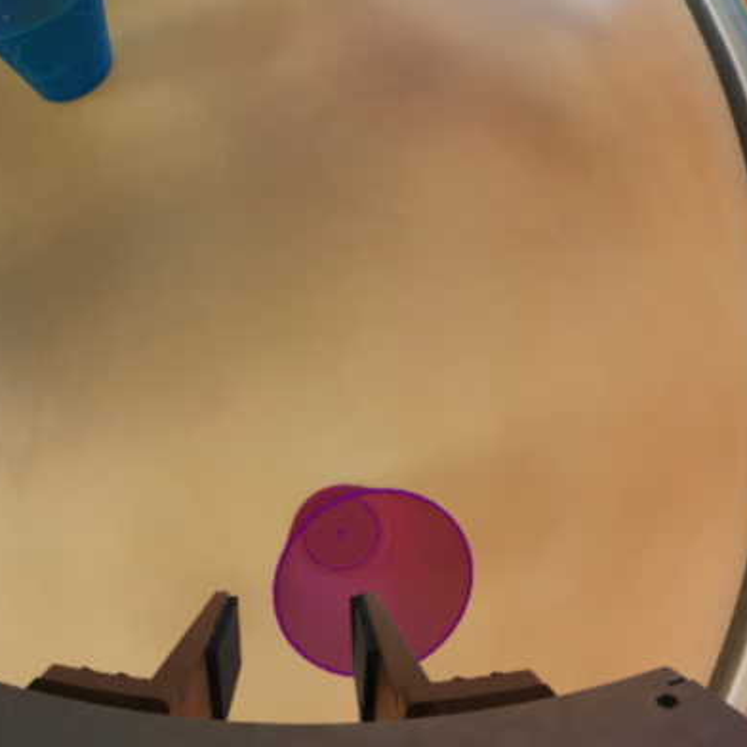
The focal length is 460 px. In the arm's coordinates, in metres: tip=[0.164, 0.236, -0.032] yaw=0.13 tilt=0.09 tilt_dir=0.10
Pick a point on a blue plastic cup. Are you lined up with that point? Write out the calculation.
Blue plastic cup: at (42, 25)
Spot straight below the gripper: (286, 569)
Offset right in the image ≈ -0.123 m
Offset up in the image ≈ 0.258 m
Image right, in the arm's axes = (cos(yaw), sin(yaw)) = (cos(0.13), sin(0.13)) = (0.992, 0.130)
Image up, in the arm's axes = (-sin(yaw), cos(yaw)) = (-0.130, 0.992)
Move = offset right × image right + offset up × image up = -0.123 × (0.992, 0.130) + 0.258 × (-0.130, 0.992) = (-0.156, 0.240) m
New position = tip + move = (0.164, 0.236) + (-0.156, 0.240) = (0.008, 0.476) m
Length of the move = √((-0.156)² + 0.240²) = 0.286 m
Lined up (within 0.02 m)? 0.286 ≥ 0.02, so no
